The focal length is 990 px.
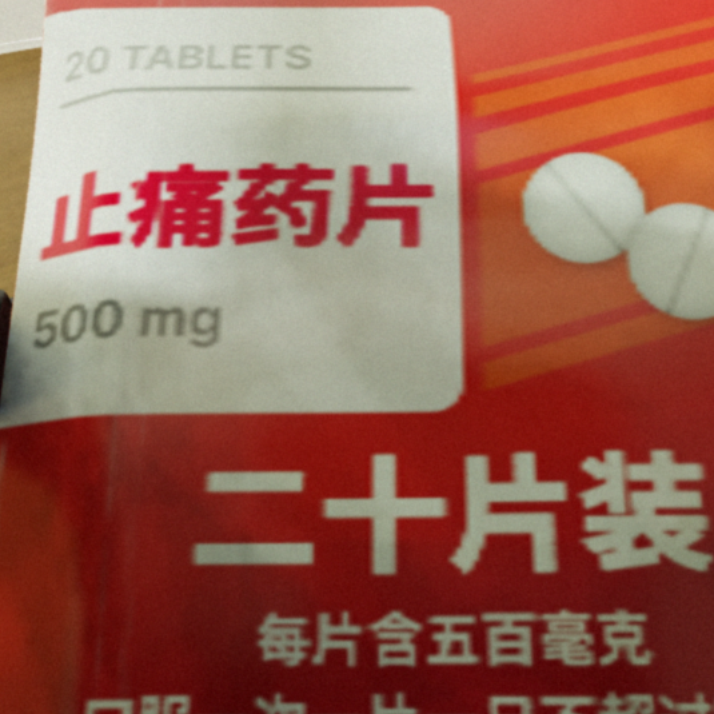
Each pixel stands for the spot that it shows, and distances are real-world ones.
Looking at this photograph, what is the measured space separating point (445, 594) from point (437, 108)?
0.036 meters

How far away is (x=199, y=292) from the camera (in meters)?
0.072

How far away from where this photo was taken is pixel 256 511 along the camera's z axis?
6.7cm

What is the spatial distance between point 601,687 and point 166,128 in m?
0.050

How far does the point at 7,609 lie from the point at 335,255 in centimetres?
3.3

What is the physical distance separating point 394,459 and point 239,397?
0.038 ft

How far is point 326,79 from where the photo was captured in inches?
3.07

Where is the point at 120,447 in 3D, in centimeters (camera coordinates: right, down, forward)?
(-1.6, 0.6, 6.9)

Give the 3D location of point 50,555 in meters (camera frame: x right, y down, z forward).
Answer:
(-0.021, 0.013, 0.069)

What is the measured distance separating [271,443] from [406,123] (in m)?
0.027

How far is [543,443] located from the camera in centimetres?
6.8

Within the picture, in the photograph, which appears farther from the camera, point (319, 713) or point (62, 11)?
point (62, 11)

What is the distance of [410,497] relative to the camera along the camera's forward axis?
67mm

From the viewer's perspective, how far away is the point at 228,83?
7.8cm

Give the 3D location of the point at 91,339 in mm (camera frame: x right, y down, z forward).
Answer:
(-19, -1, 72)

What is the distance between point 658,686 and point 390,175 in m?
0.040

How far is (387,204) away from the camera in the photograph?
0.073 m

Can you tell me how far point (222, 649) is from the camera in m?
0.065

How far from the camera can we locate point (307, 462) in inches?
2.68

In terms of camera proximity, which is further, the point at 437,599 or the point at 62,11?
the point at 62,11
